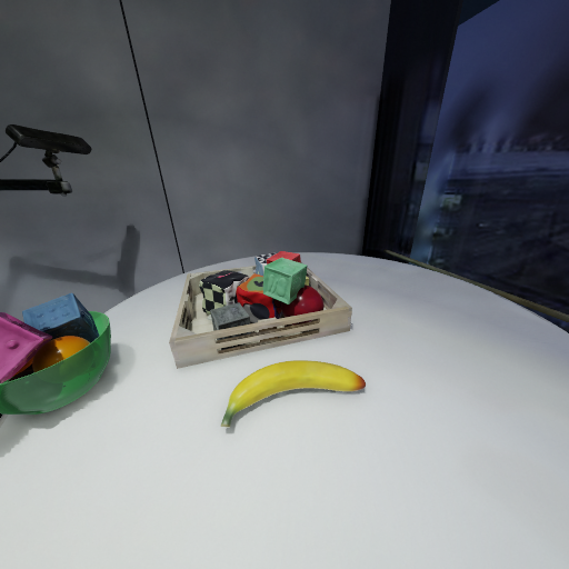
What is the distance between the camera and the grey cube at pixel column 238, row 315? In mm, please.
383

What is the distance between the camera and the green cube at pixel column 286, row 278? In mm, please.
360

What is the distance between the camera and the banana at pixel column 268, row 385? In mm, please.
281

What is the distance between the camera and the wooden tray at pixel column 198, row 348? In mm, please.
345

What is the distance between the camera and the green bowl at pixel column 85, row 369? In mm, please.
282

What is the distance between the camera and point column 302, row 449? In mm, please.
240

